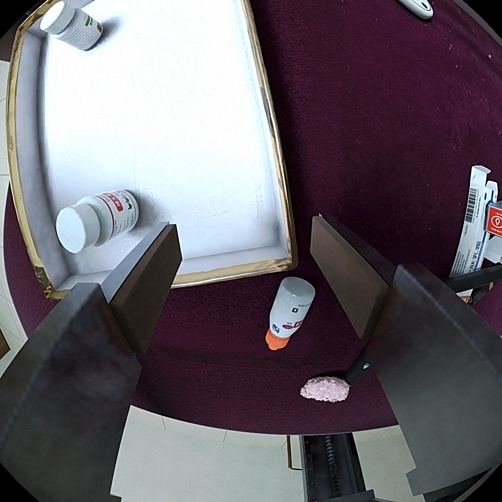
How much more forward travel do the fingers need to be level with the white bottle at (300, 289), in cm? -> About 5.3 cm
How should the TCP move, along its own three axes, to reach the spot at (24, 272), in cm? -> Left 31.2 cm / down 8.6 cm / forward 10.8 cm
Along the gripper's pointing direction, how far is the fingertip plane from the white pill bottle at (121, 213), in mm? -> About 65 mm
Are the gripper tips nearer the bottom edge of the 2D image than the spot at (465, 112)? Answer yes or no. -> Yes
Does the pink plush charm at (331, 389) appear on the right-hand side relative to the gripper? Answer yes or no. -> Yes
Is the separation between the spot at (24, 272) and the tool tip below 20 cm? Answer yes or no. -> No
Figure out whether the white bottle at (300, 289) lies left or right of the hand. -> Right
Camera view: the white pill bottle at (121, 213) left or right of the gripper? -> Left
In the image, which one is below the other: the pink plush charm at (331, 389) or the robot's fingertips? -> The pink plush charm at (331, 389)
